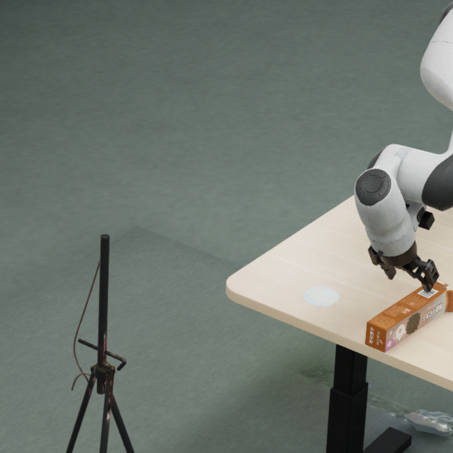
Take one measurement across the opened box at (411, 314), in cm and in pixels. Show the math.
Real size ≈ 7.0 cm
Opposite edges: (402, 298), (420, 328)
Size in the image = √((420 - 402)² + (328 - 298)²) = 35 px
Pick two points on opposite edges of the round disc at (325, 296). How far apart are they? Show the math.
Real size ≈ 7.5 cm
Opposite edges: (303, 296), (339, 296)
Size in the image = 339 - 303 = 36 px
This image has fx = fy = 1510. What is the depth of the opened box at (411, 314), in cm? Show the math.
Depth = focal length × real size / size in the image = 1510 × 7.0 / 35 = 302.0 cm
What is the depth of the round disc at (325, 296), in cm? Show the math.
Depth = focal length × real size / size in the image = 1510 × 7.5 / 36 = 314.6 cm
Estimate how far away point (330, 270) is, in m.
3.245
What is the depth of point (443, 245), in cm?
337.5
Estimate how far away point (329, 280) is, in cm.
320.9
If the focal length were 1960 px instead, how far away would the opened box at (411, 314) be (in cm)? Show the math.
Depth = focal length × real size / size in the image = 1960 × 7.0 / 35 = 392.0 cm
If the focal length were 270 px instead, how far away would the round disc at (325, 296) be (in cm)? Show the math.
Depth = focal length × real size / size in the image = 270 × 7.5 / 36 = 56.2 cm
